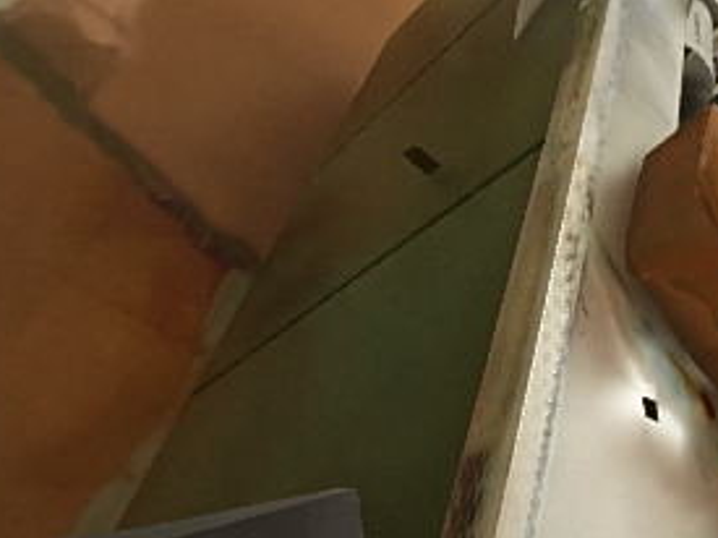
Guess how far the surface at [701, 252] is from the lens. Don't use digits.
Forty-six centimetres.
Quick one: depth of the surface at [369, 471]? Don't use digits.
Fifty centimetres.
Depth to the surface at [173, 481], please. Don't use digits.
Ninety-four centimetres.
What distance is the surface at [259, 447] from the camera at? Don't use digits.
Seventy-four centimetres.
Depth to the surface at [463, 168], please. Don't use digits.
Seventy-four centimetres.
Range to the surface at [575, 275]? Don't use digits.
Forty-four centimetres.
What's the range from the camera to the surface at [481, 215]? Don't use digits.
Sixty-two centimetres.
